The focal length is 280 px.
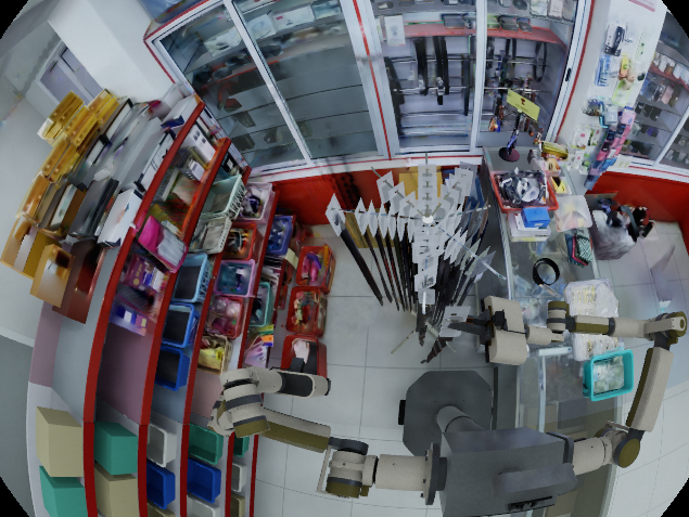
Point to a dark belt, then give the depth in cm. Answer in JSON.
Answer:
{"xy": [443, 338], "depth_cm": 59.7}

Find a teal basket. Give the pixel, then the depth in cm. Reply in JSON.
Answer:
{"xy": [600, 371], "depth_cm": 88.2}

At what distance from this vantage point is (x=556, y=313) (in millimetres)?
535

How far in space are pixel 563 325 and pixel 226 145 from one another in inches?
74.86

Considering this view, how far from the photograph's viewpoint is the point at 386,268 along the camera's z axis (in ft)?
4.207

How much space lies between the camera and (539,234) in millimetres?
1240

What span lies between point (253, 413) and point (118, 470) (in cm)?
123.4

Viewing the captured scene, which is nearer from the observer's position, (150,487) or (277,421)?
(277,421)

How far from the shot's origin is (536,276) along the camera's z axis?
3.945 feet

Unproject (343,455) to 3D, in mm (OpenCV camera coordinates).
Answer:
(-3, 475, 563)

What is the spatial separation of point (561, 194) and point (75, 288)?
2.525 meters

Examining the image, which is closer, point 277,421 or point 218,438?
point 277,421

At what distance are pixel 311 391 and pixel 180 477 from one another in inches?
56.35

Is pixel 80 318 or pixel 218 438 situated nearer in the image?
pixel 80 318

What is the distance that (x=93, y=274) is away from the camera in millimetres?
904

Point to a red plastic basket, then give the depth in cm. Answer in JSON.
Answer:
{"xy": [512, 186], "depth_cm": 131.9}

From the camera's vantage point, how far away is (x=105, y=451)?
2.380 ft

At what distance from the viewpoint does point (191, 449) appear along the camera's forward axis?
136.5 centimetres

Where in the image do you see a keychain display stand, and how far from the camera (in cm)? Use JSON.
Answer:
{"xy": [512, 153], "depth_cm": 157.1}

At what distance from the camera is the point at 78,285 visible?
0.821m

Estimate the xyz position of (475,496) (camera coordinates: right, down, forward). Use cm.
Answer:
(27.6, 50.3, 39.5)
